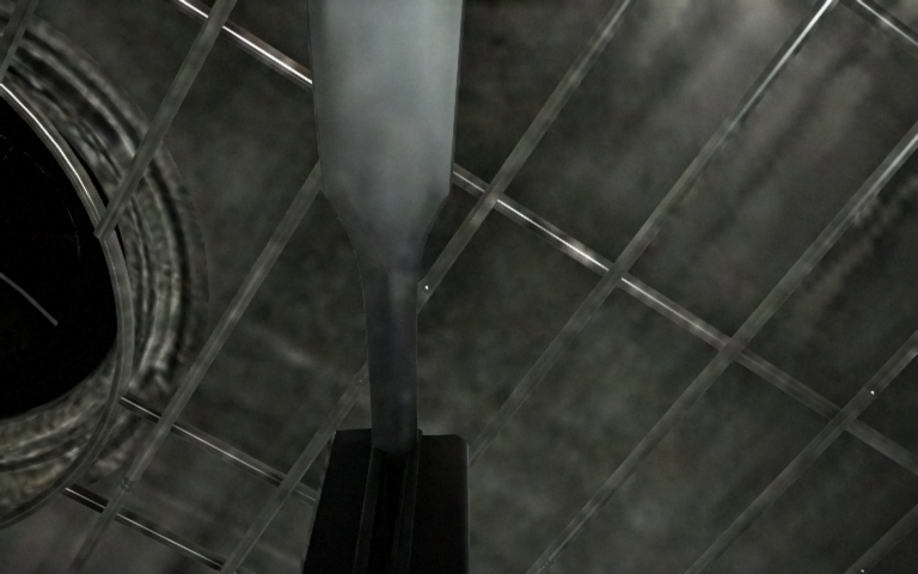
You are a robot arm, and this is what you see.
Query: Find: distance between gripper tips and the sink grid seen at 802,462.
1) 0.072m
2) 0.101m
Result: 2
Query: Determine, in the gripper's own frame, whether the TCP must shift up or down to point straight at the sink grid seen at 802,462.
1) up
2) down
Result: 2
